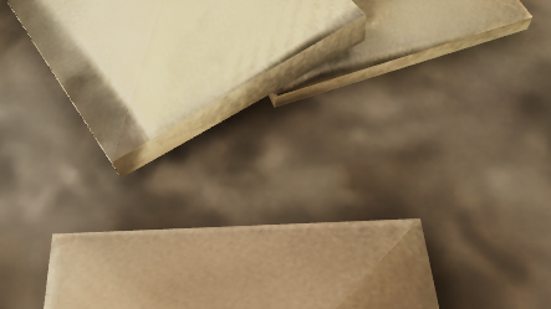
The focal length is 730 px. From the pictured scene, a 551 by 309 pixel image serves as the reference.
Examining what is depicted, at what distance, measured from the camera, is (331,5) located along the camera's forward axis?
0.16 m

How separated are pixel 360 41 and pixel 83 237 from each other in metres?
0.07

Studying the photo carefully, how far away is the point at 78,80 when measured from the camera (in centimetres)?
15.7

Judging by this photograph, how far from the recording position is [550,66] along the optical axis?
0.574 ft

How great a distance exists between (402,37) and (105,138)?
72mm

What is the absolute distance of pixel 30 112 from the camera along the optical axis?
162 mm

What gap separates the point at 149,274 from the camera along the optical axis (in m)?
0.13

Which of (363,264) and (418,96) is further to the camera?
(418,96)

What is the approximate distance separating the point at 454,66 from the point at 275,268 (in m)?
0.07

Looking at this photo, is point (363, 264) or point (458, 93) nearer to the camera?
point (363, 264)

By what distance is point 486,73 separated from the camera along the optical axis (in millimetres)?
173

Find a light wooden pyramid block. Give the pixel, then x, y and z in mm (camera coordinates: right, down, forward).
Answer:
(189, 36), at (-19, -26, 157)

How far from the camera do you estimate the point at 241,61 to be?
154 millimetres

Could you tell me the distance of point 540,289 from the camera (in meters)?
0.14

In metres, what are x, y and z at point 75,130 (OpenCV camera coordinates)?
(-0.044, -0.005, 0.160)

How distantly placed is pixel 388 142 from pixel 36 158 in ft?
0.25

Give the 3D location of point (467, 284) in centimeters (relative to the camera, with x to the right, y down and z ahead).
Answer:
(3.6, 2.5, 14.3)
